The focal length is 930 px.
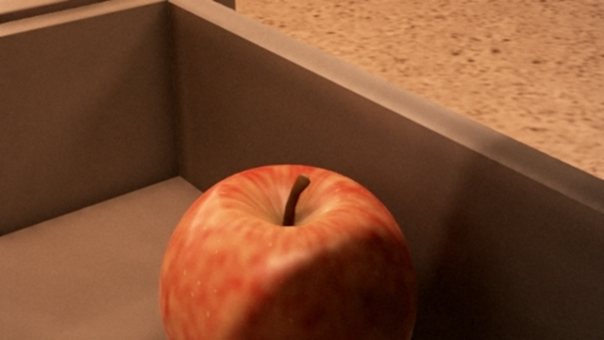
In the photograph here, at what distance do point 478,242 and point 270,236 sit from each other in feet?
0.224

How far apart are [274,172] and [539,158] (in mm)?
80

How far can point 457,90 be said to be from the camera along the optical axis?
1.924 meters

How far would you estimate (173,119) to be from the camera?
42.4cm

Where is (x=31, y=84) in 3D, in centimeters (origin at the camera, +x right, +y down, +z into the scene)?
(-10.8, -3.4, 37.4)

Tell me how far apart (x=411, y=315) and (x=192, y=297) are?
0.213 ft

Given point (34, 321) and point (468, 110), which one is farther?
point (468, 110)

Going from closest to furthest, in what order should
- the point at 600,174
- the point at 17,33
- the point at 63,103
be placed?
the point at 17,33
the point at 63,103
the point at 600,174

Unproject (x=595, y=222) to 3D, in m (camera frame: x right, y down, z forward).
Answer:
(0.078, 0.014, 0.246)

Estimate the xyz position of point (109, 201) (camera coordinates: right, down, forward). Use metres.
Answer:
(-0.086, 0.014, 0.417)

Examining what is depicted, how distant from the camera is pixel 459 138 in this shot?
28.1 cm

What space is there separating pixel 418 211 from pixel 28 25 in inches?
6.87

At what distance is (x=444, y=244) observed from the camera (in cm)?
29.8

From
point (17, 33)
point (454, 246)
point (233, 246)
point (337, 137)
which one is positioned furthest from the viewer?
point (17, 33)

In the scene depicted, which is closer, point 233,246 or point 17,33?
point 233,246

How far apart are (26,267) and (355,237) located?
0.546 feet

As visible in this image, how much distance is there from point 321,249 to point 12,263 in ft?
0.556

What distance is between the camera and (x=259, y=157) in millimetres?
375

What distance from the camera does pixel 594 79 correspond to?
1972 millimetres

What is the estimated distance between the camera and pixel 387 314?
0.264 metres

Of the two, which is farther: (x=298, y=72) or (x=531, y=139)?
(x=531, y=139)

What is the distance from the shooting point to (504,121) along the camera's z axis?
179.3cm

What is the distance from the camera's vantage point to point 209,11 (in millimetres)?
384
